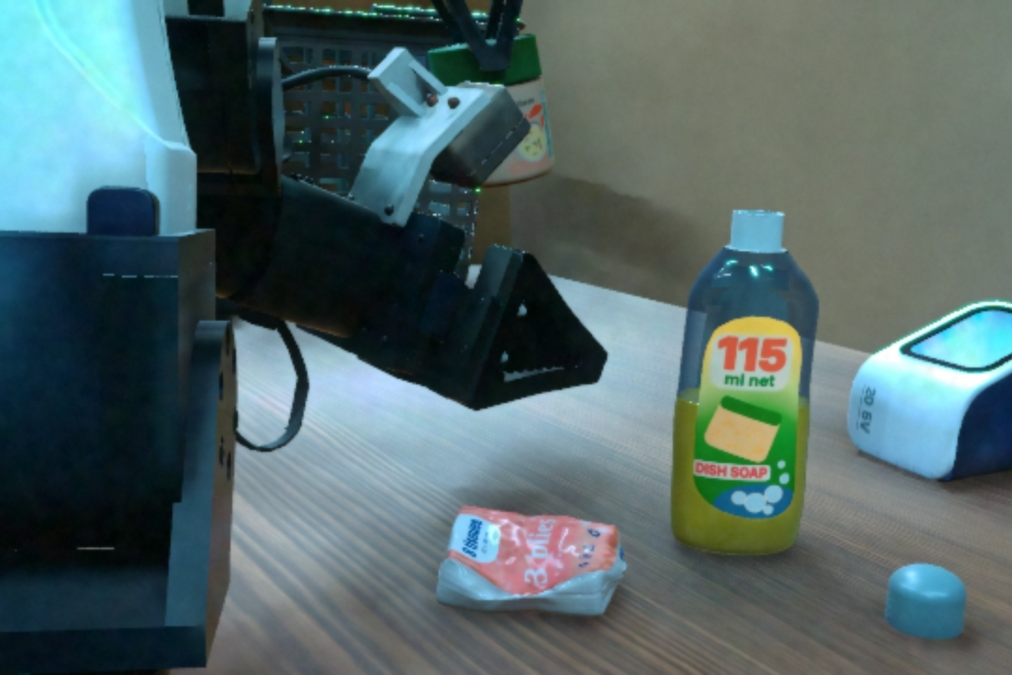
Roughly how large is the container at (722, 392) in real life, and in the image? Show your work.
Actual span ~ 15.8 cm
Opposite edges: (731, 554), (757, 210)
Span in the image = sqrt((757 - 731)**2 + (554 - 210)**2) = 345 px
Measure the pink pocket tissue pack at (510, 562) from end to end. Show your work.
Actual span ~ 7.2 cm
Opposite edges: (444, 556), (623, 574)
Span in the image = sqrt((623 - 444)**2 + (574 - 556)**2) = 180 px
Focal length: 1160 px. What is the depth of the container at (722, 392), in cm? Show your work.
Depth = focal length * actual span / span in the image = 1160 * 15.8 / 345 = 53.1 cm
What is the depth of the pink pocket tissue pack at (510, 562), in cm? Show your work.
Depth = focal length * actual span / span in the image = 1160 * 7.2 / 180 = 46.4 cm
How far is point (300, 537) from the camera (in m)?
0.536
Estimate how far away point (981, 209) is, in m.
0.927
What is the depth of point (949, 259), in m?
0.956
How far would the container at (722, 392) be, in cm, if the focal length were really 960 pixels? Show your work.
Depth = focal length * actual span / span in the image = 960 * 15.8 / 345 = 44.0 cm
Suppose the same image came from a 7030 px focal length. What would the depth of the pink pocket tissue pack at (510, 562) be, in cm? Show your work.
Depth = focal length * actual span / span in the image = 7030 * 7.2 / 180 = 281.2 cm
